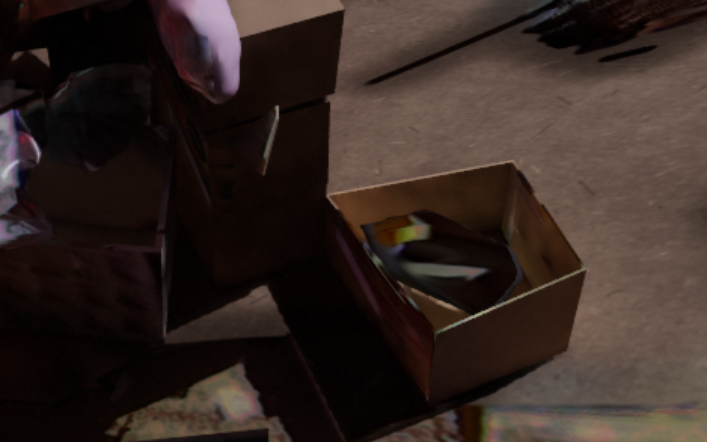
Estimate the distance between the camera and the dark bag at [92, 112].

280 cm

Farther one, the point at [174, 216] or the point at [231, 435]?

the point at [174, 216]

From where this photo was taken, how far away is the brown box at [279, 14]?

245 cm

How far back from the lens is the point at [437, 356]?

265 cm

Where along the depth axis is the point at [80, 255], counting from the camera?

263 cm

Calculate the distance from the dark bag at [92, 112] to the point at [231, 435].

80 cm

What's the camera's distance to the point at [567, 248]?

274 cm

